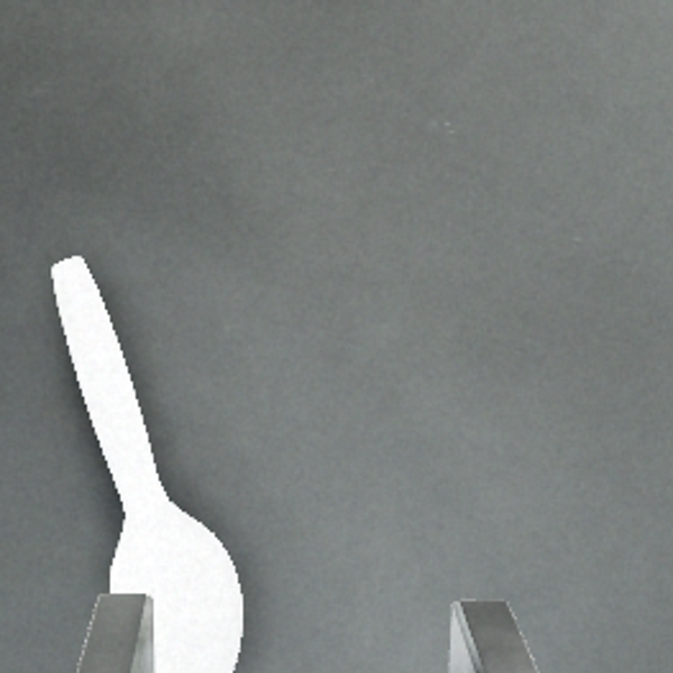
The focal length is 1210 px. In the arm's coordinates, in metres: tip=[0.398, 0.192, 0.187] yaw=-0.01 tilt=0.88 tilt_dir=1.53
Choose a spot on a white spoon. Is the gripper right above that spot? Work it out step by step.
White spoon: at (177, 546)
Where the gripper would land: below the picture
Gap right in the picture ~ -0.022 m
Gap up in the picture ~ 0.082 m
Picture right, in the arm's axes = (cos(yaw), sin(yaw)) = (cos(-0.01), sin(-0.01)) = (1.000, -0.010)
Picture up, in the arm's axes = (-sin(yaw), cos(yaw)) = (0.010, 1.000)
Move = gap right * picture right + gap up * picture up = -0.022 * (1.000, -0.010) + 0.082 * (0.010, 1.000) = (-0.021, 0.082) m
Goal = tip + move = (0.398, 0.192) + (-0.021, 0.082) = (0.377, 0.274) m
Length of the move = sqrt((-0.021)**2 + 0.082**2) = 0.085 m
Lined up (within 0.02 m)? 0.085 >= 0.02, so no
